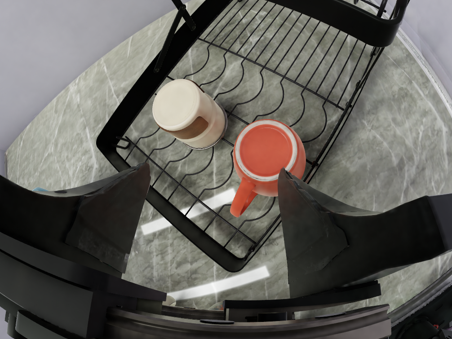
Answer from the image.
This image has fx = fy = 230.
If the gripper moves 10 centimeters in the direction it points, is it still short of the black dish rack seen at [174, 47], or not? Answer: yes
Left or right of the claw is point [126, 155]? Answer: left
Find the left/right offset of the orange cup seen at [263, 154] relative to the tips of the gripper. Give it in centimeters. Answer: 4.0 centimeters to the right
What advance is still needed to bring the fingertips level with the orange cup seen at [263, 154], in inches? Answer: 1.7 inches
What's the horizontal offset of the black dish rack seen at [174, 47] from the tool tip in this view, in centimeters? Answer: 8.4 centimeters to the left
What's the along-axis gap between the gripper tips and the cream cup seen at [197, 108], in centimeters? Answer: 10.9 centimeters
